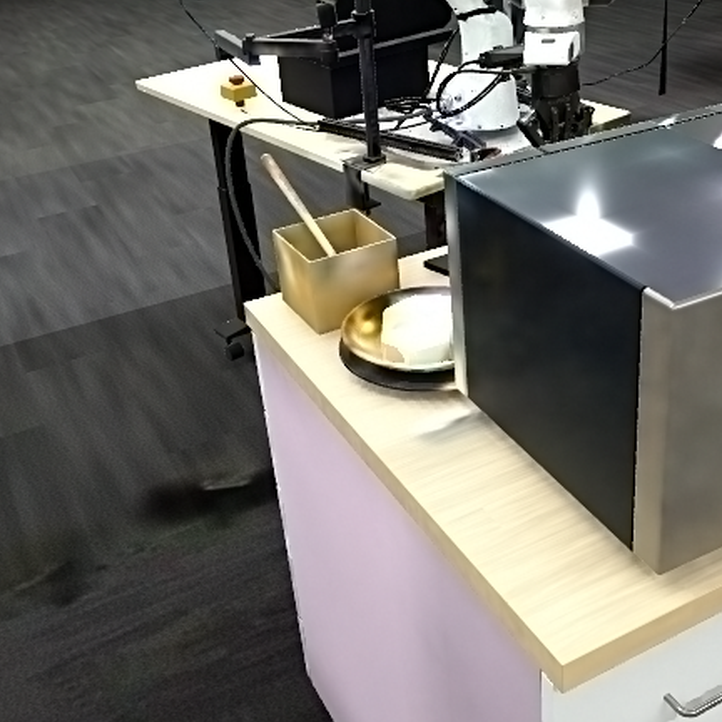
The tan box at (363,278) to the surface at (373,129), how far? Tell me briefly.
It's about 2.7 ft.
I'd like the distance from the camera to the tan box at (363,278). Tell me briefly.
Around 4.6 ft.
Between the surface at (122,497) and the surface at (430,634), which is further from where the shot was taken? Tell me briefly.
It would be the surface at (122,497).
